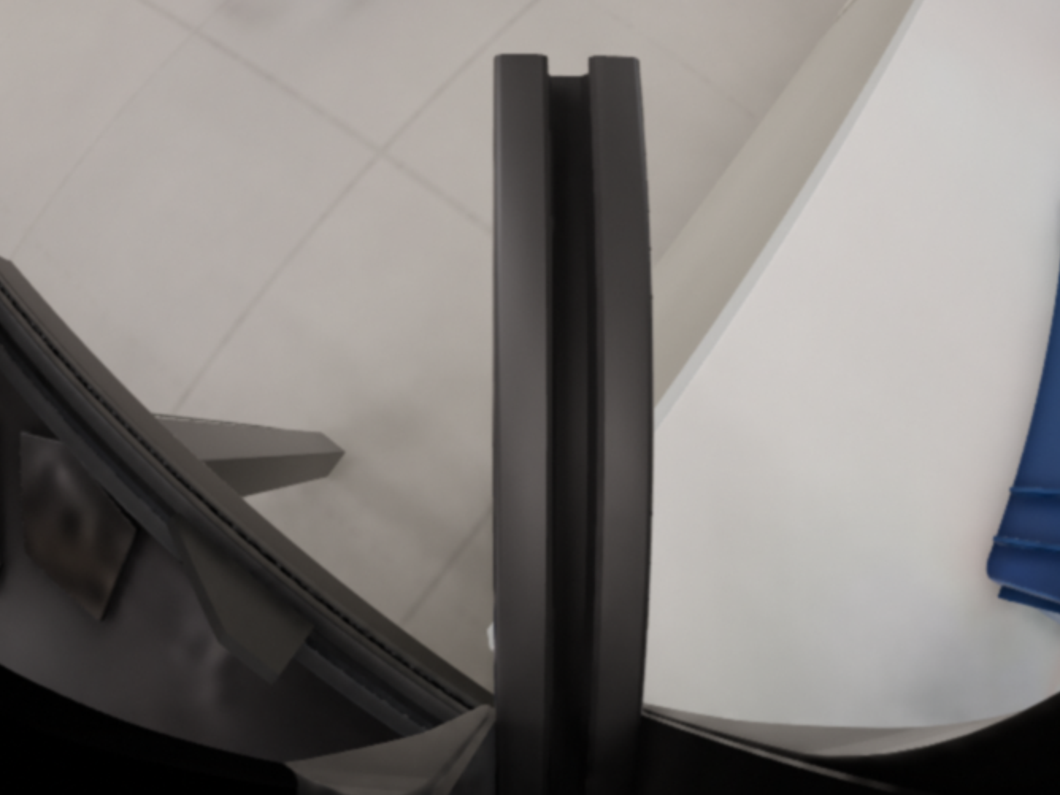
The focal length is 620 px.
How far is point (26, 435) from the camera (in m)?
0.20
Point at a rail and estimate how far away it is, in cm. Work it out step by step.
Position in the image: (546, 614)
Opposite edges: (492, 457), (653, 457)
Size in pixels = 653 - 492 = 161 px
True size ≈ 2.0 cm
Depth = focal length × true size / size in pixels = 620 × 2.0 / 161 = 7.7 cm
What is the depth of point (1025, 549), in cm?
22.1
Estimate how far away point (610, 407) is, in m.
0.07
